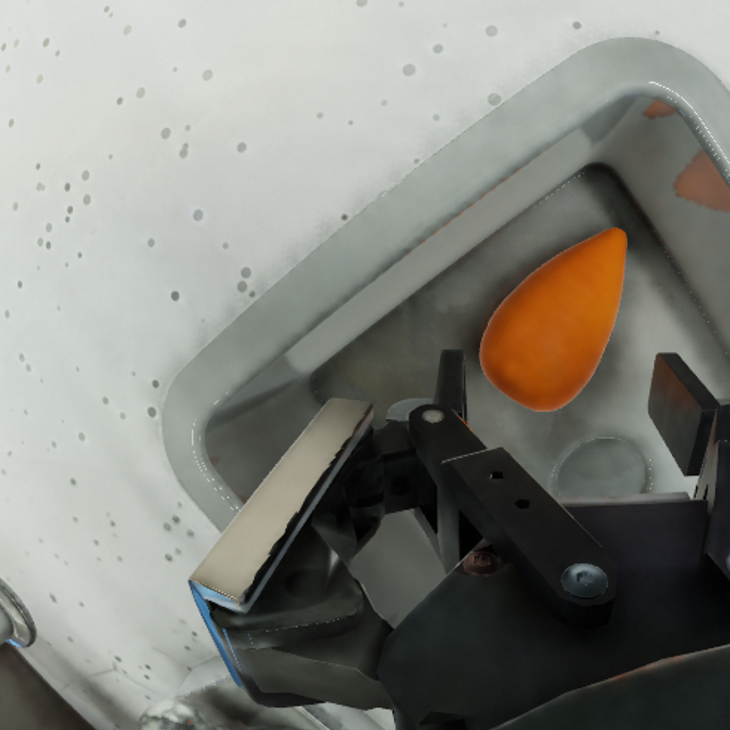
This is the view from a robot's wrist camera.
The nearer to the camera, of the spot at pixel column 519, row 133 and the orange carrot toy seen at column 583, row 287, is the spot at pixel column 519, row 133.
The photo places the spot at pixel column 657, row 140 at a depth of 0.126 meters.
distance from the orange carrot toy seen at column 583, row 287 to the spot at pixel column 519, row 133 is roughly 0.063 meters
